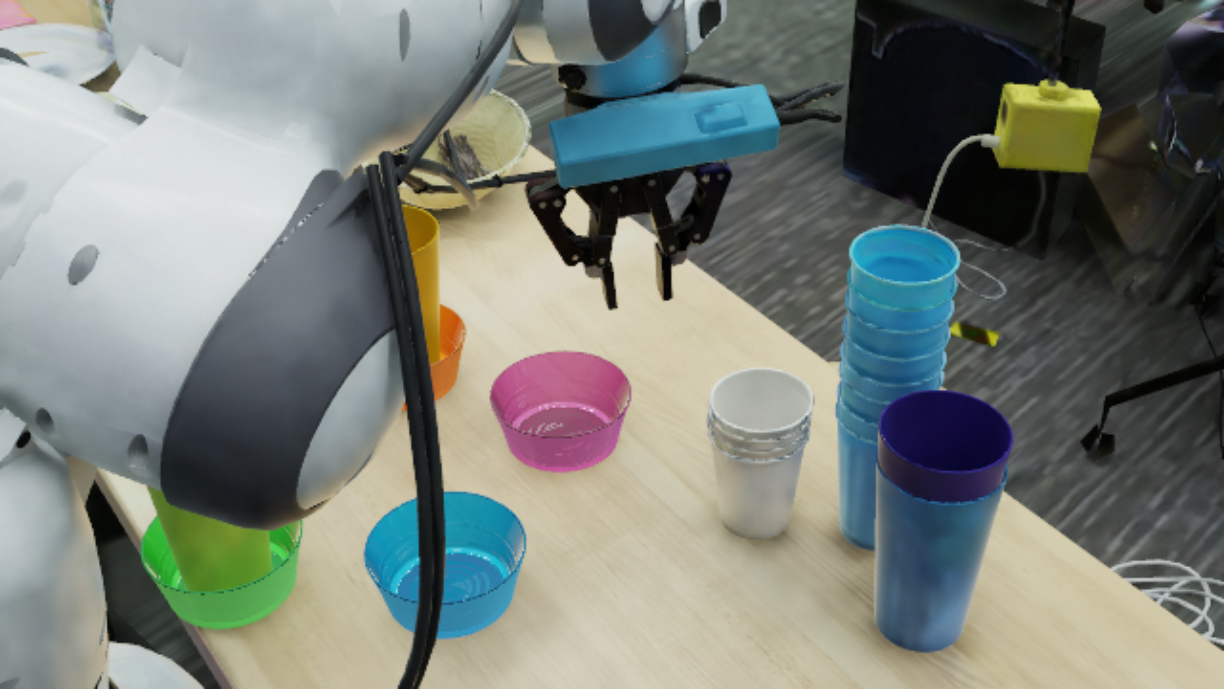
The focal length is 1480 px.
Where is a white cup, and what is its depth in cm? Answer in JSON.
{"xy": [756, 406], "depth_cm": 115.9}
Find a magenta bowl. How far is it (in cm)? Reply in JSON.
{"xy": [557, 408], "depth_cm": 129.3}
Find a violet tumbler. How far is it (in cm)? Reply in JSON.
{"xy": [972, 460], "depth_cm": 103.2}
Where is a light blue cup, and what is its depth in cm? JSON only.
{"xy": [896, 391], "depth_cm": 104.2}
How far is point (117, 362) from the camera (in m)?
0.434
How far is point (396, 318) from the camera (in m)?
0.460
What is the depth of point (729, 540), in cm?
116.0
